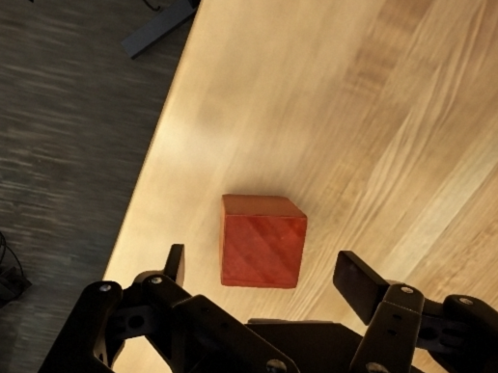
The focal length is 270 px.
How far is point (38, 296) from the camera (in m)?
1.426
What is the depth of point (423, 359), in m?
0.264
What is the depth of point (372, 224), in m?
0.217
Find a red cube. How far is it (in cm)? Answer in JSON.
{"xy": [258, 238], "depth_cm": 16.6}
